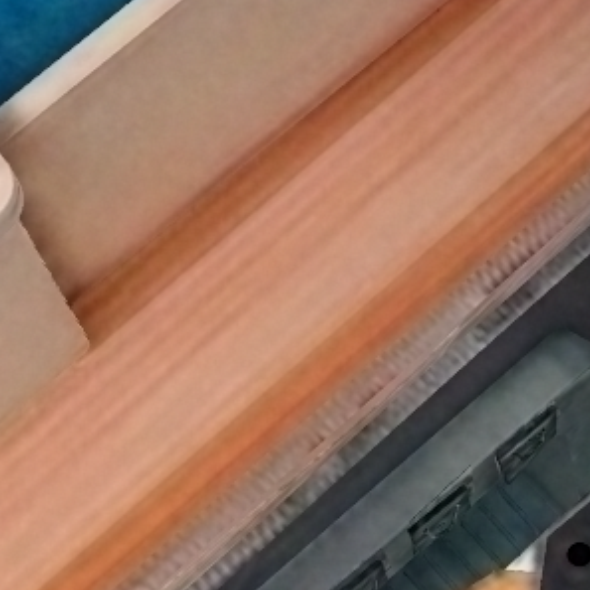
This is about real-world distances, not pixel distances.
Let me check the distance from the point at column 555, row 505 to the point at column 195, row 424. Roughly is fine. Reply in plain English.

The distance of the point at column 555, row 505 from the point at column 195, row 424 is about 0.27 m.

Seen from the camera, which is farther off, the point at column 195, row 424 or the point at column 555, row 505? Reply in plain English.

Of the point at column 195, row 424 and the point at column 555, row 505, the more remote from the camera is the point at column 555, row 505.

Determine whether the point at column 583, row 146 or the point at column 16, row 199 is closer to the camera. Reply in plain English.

Between the point at column 583, row 146 and the point at column 16, row 199, the one closer to the camera is the point at column 16, row 199.

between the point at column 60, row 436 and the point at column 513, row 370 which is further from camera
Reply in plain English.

In terms of distance to the camera, between the point at column 60, row 436 and the point at column 513, row 370 the larger belongs to the point at column 513, row 370.

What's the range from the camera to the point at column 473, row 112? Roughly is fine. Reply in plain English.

By my estimate, the point at column 473, row 112 is 0.69 m from the camera.

